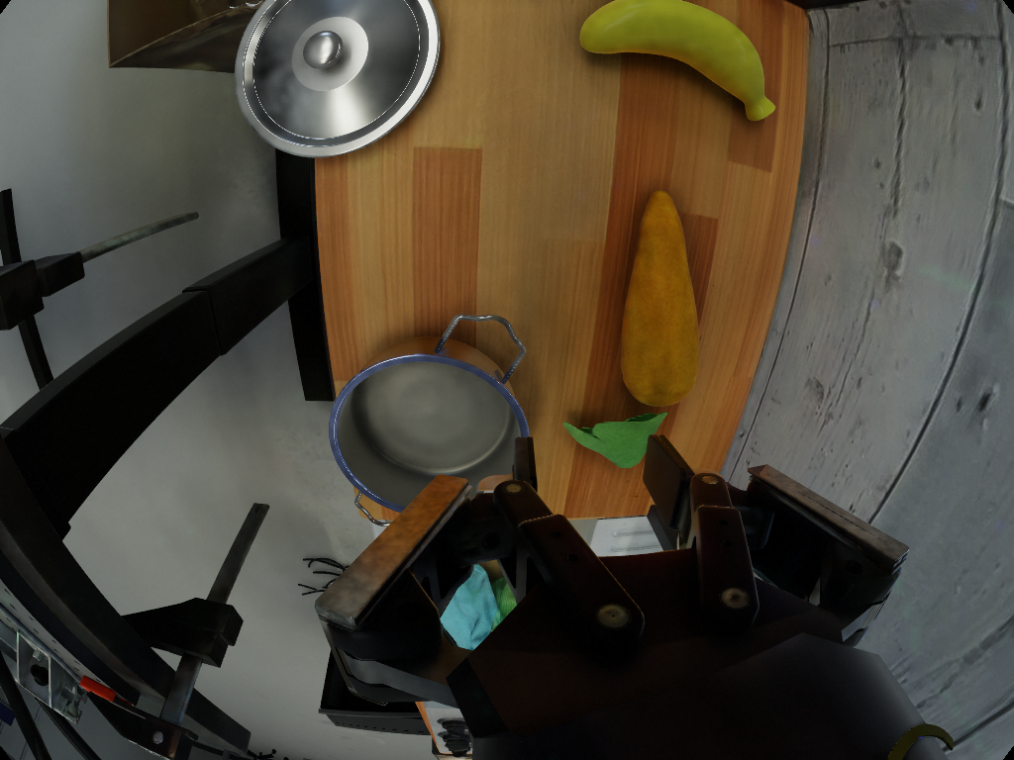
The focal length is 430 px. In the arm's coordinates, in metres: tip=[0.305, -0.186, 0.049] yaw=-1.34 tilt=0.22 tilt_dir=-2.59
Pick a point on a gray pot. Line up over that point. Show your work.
Gray pot: at (451, 407)
Spot straight below the gripper: (562, 378)
Error right in the picture ≈ -0.060 m
Error up in the picture ≈ -0.015 m
Picture right, in the arm's axes = (cos(yaw), sin(yaw)) = (cos(-1.34), sin(-1.34)) = (0.229, -0.973)
Picture up, in the arm's axes = (-sin(yaw), cos(yaw)) = (0.973, 0.229)
Move = error right × picture right + error up × picture up = -0.060 × (0.229, -0.973) + (-0.015) × (0.973, 0.229) = (-0.028, 0.055) m
New position = tip + move = (0.305, -0.186) + (-0.028, 0.055) = (0.277, -0.131) m
Length of the move = √((-0.028)² + 0.055²) = 0.062 m
Lined up already (within 0.02 m)? 0.062 ≥ 0.02, so no
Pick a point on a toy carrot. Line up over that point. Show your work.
Toy carrot: at (649, 311)
Spot straight below the gripper: (562, 378)
Error right in the picture ≈ 0.033 m
Error up in the picture ≈ 0.047 m
Picture right, in the arm's axes = (cos(yaw), sin(yaw)) = (cos(-1.34), sin(-1.34)) = (0.229, -0.973)
Picture up, in the arm's axes = (-sin(yaw), cos(yaw)) = (0.973, 0.229)
Move = error right × picture right + error up × picture up = 0.033 × (0.229, -0.973) + 0.047 × (0.973, 0.229) = (0.053, -0.021) m
New position = tip + move = (0.305, -0.186) + (0.053, -0.021) = (0.358, -0.207) m
Length of the move = √(0.053² + (-0.021)²) = 0.057 m
Lined up already (within 0.02 m)? 0.057 ≥ 0.02, so no
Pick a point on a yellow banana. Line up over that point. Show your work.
Yellow banana: at (616, 24)
Spot straight below the gripper: (562, 378)
Error right in the picture ≈ 0.013 m
Error up in the picture ≈ 0.170 m
Picture right, in the arm's axes = (cos(yaw), sin(yaw)) = (cos(-1.34), sin(-1.34)) = (0.229, -0.973)
Picture up, in the arm's axes = (-sin(yaw), cos(yaw)) = (0.973, 0.229)
Move = error right × picture right + error up × picture up = 0.013 × (0.229, -0.973) + 0.170 × (0.973, 0.229) = (0.168, 0.026) m
New position = tip + move = (0.305, -0.186) + (0.168, 0.026) = (0.473, -0.160) m
Length of the move = √(0.168² + 0.026²) = 0.170 m
Lined up already (within 0.02 m)? 0.170 ≥ 0.02, so no
